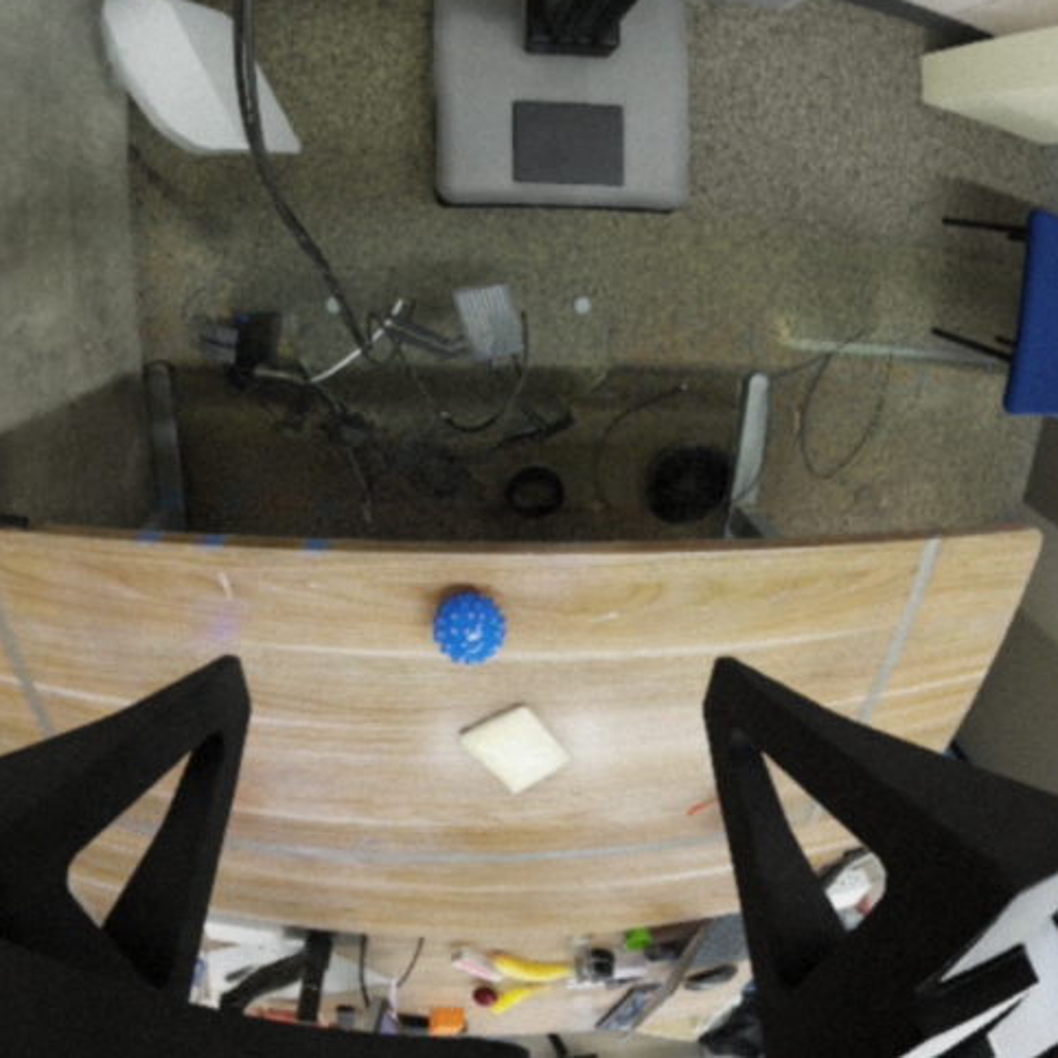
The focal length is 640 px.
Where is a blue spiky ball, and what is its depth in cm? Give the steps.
Pixel: (467, 627)
Endpoints: (433, 628), (503, 628)
Size in the image = 503 - 433 = 70 px
Physical size ≈ 5.9 cm
Depth = focal length * physical size / size in the image = 640 * 5.9 / 70 = 53.9 cm
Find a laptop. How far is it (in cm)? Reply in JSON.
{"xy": [715, 932], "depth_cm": 85.2}
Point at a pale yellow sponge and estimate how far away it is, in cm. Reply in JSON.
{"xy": [515, 765], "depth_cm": 61.5}
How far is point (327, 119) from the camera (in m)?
1.188
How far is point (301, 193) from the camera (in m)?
1.245
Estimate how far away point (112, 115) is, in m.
1.111
